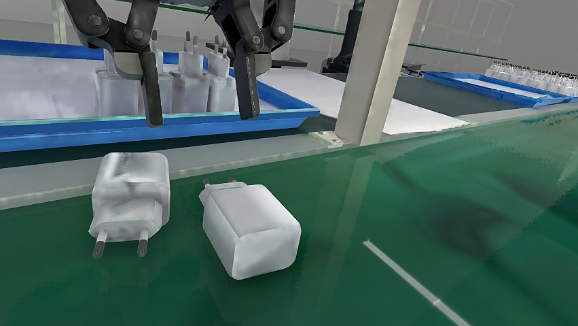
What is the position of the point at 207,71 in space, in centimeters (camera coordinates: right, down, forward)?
(-8.9, -9.9, 35.7)

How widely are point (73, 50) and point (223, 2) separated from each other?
428mm

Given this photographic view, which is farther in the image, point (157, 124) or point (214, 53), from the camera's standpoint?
point (214, 53)

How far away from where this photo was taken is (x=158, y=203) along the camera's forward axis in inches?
7.34

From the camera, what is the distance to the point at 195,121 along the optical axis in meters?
0.293

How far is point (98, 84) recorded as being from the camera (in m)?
0.282

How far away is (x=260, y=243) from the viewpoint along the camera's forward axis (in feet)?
0.540

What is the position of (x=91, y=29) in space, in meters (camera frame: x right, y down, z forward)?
(-0.092, -0.062, 0.154)

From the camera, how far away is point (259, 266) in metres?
0.172

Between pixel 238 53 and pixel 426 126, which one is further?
pixel 426 126

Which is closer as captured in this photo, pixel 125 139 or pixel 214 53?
pixel 125 139

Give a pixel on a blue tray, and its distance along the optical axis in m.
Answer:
[281,116], 0.351 m

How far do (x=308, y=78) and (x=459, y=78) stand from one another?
0.878 m

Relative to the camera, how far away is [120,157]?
20.4 cm

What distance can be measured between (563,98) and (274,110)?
1186 mm

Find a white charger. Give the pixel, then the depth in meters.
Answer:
(261, 239), 0.163 meters

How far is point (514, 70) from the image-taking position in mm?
1349

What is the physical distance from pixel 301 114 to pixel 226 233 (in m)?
0.226

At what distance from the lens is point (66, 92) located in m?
0.351
